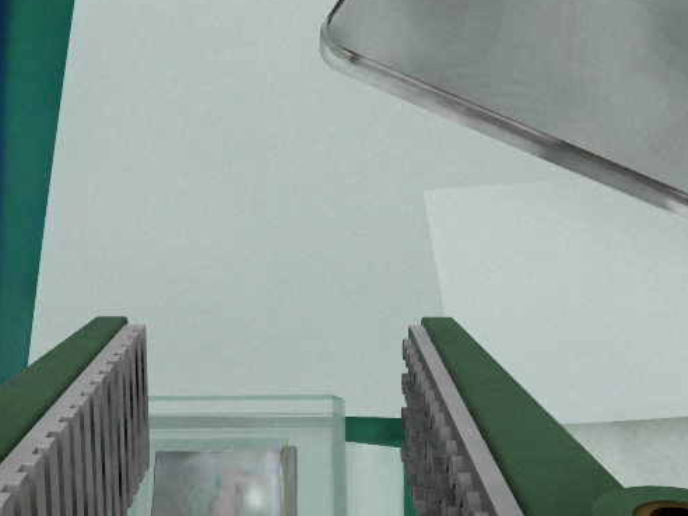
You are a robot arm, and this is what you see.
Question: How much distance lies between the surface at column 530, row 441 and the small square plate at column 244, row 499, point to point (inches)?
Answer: 3.9 in.

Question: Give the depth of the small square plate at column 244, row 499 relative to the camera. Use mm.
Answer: 170 mm.

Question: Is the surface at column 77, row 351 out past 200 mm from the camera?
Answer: No.

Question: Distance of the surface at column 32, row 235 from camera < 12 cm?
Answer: No.

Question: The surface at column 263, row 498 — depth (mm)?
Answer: 170 mm.

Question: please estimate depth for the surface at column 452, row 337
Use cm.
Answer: 11.9 cm.

